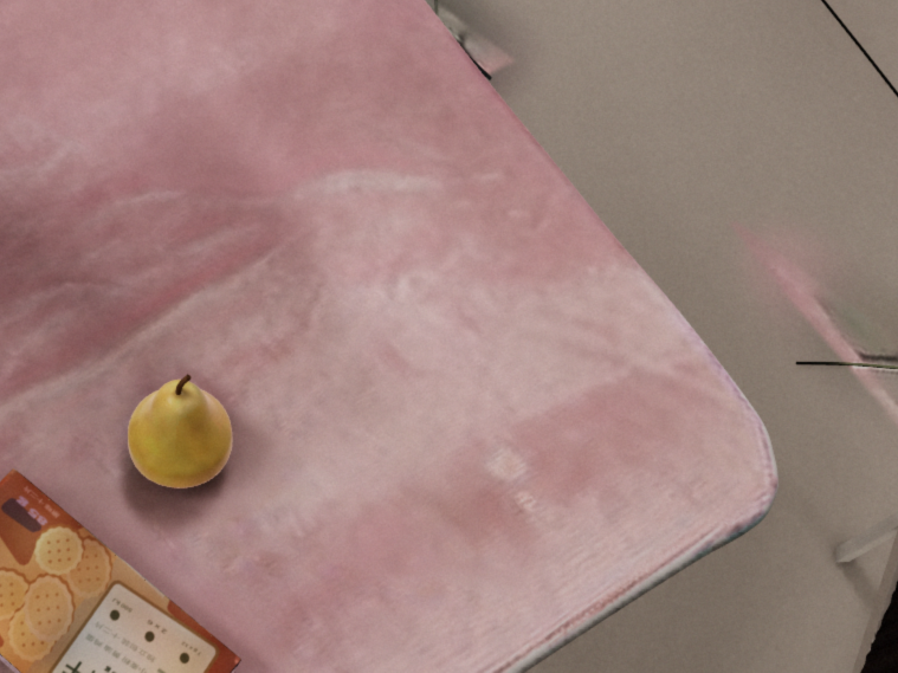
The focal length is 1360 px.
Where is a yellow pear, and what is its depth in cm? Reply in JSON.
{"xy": [162, 425], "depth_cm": 91.3}
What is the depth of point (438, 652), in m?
0.948
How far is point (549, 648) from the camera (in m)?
0.964
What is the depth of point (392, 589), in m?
0.962
